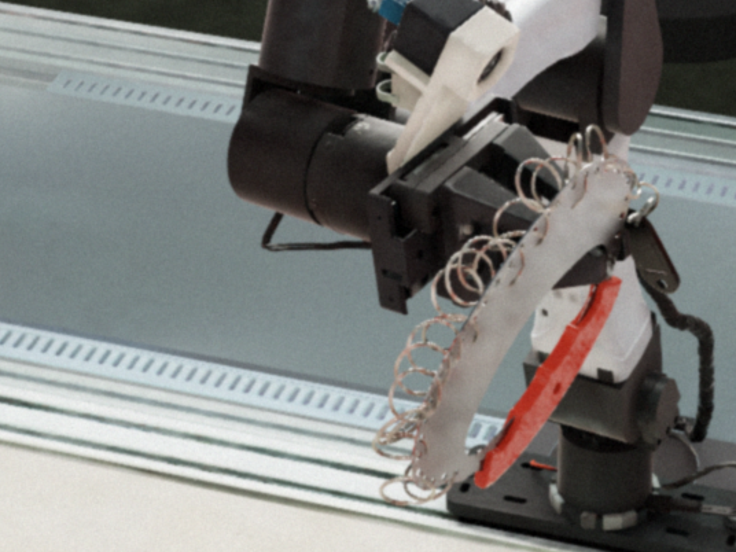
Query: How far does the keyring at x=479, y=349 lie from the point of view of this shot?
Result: Close to 1.3 metres.
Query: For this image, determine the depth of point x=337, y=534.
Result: 2.0 metres.
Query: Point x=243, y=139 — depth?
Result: It's roughly 1.5 metres from the lens.
